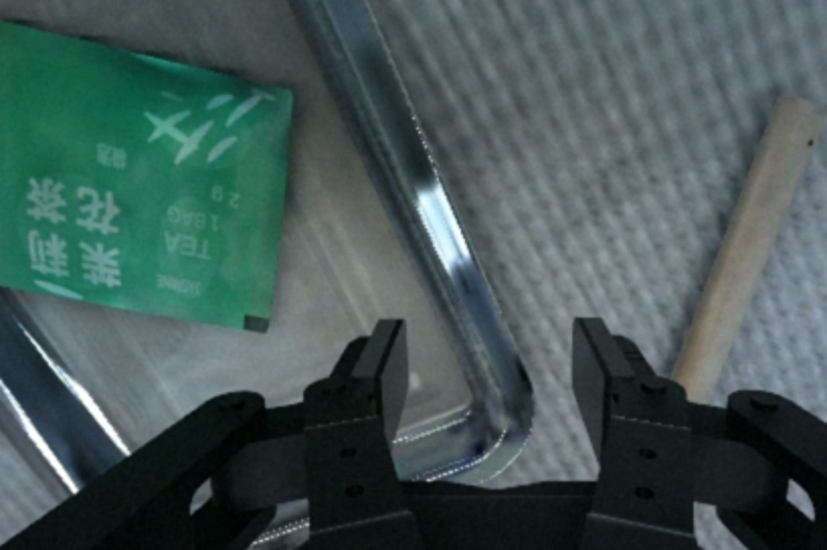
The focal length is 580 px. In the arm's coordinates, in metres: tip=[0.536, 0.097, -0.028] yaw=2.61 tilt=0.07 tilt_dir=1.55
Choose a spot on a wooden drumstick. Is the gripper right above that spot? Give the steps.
Wooden drumstick: at (759, 223)
Spot straight below the gripper: (482, 292)
Gap right in the image ≈ 0.094 m
Gap up in the image ≈ 0.022 m
Image right, in the arm's axes = (cos(yaw), sin(yaw)) = (cos(2.61), sin(2.61)) = (-0.862, 0.507)
Image up, in the arm's axes = (-sin(yaw), cos(yaw)) = (-0.507, -0.862)
Move = gap right × image right + gap up × image up = 0.094 × (-0.862, 0.507) + 0.022 × (-0.507, -0.862) = (-0.092, 0.029) m
New position = tip + move = (0.536, 0.097) + (-0.092, 0.029) = (0.444, 0.126) m
Length of the move = √((-0.092)² + 0.029²) = 0.096 m
Lined up (within 0.02 m)? 0.096 ≥ 0.02, so no
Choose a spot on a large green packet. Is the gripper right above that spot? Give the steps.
Large green packet: at (114, 154)
Spot straight below the gripper: (482, 292)
Gap right in the image ≈ -0.121 m
Gap up in the image ≈ 0.048 m
Image right, in the arm's axes = (cos(yaw), sin(yaw)) = (cos(2.61), sin(2.61)) = (-0.862, 0.507)
Image up, in the arm's axes = (-sin(yaw), cos(yaw)) = (-0.507, -0.862)
Move = gap right × image right + gap up × image up = -0.121 × (-0.862, 0.507) + 0.048 × (-0.507, -0.862) = (0.080, -0.103) m
New position = tip + move = (0.536, 0.097) + (0.080, -0.103) = (0.616, -0.006) m
Length of the move = √(0.080² + (-0.103)²) = 0.130 m
Lined up (within 0.02 m)? 0.130 ≥ 0.02, so no
